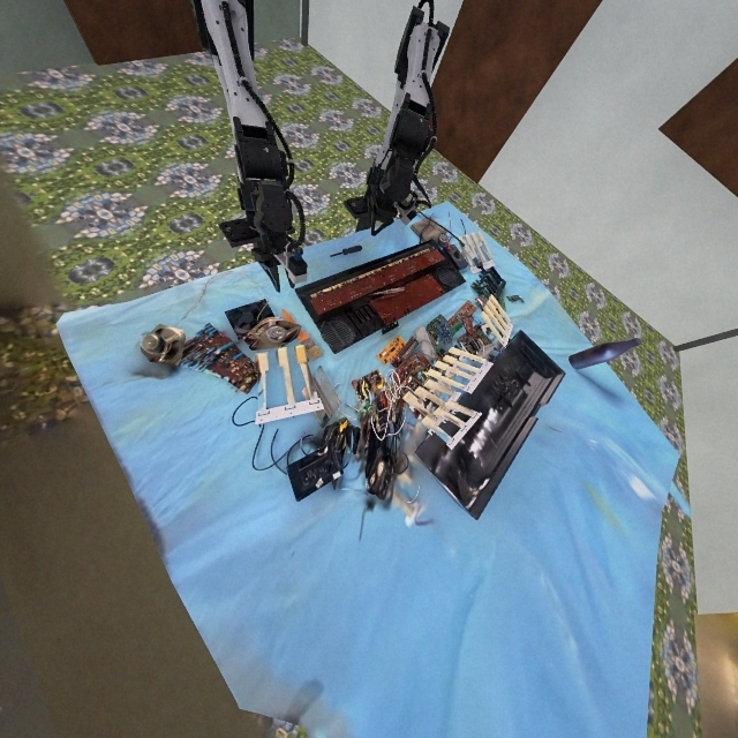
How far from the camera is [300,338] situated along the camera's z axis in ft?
2.141

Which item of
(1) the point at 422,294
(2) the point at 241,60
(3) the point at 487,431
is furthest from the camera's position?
(1) the point at 422,294

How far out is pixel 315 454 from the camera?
54.1 centimetres

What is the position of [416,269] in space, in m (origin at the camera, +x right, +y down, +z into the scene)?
(0.177, -0.370, 0.863)

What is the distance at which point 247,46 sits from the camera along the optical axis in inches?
15.45

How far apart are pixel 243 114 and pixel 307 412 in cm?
57.7

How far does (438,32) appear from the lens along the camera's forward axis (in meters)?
0.520

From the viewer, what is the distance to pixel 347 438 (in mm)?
597

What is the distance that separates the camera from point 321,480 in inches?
20.79

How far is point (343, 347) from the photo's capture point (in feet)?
2.267

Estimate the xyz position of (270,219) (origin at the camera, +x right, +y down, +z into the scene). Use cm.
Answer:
(-18.0, -27.3, 42.6)

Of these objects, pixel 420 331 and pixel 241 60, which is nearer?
pixel 241 60

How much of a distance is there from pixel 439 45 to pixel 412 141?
0.243 m

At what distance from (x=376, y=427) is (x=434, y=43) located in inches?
35.35

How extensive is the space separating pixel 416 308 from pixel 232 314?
574mm

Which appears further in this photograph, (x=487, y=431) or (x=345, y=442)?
(x=487, y=431)

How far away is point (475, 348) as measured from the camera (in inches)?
32.40
